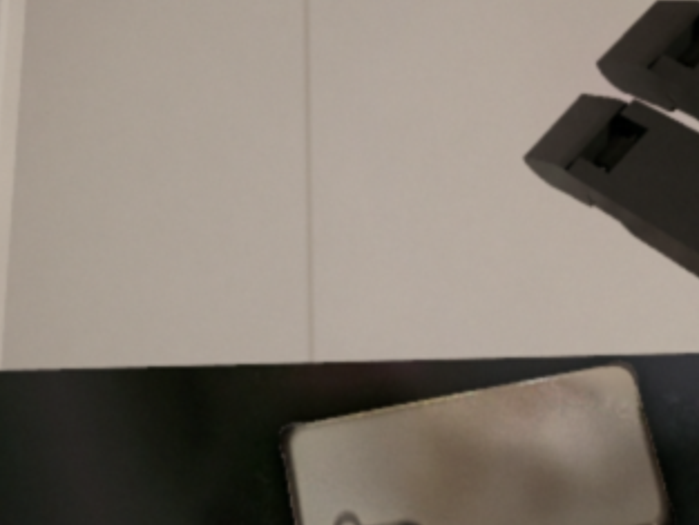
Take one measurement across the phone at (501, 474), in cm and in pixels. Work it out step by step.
True span: about 17.1 cm
Opposite edges: (294, 514), (654, 446)
Span in pixels = sqrt((654 - 294)^2 + (514 - 446)^2) = 366 px
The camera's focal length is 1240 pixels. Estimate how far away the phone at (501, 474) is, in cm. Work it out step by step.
Depth = focal length * true span / span in pixels = 1240 * 17.1 / 366 = 57.9 cm
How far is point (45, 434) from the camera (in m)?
0.616
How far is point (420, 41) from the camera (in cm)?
159.6
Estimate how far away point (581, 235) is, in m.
1.498
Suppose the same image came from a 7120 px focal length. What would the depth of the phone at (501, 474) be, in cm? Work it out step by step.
Depth = focal length * true span / span in pixels = 7120 * 17.1 / 366 = 332.7 cm
